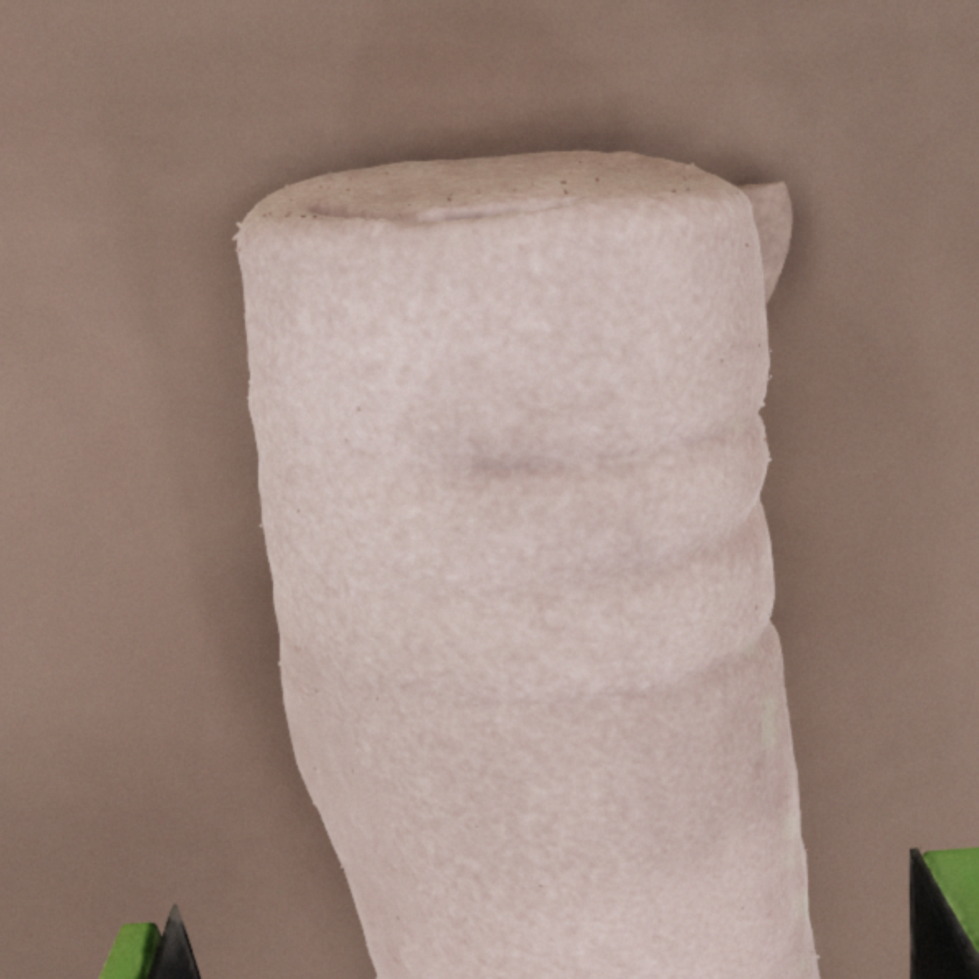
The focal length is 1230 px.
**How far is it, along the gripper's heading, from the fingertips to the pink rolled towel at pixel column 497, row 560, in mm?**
37 mm

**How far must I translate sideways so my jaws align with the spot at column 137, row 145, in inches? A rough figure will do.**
3 in to the left

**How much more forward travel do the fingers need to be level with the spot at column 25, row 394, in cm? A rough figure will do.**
11 cm

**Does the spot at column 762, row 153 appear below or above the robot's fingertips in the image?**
above

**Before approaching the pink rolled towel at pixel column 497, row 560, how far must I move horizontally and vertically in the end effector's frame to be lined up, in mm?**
7 mm to the left, 30 mm up

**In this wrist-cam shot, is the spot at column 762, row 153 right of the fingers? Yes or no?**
yes

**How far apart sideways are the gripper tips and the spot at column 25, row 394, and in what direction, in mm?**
105 mm to the left

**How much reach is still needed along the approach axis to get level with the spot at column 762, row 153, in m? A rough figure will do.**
0.11 m

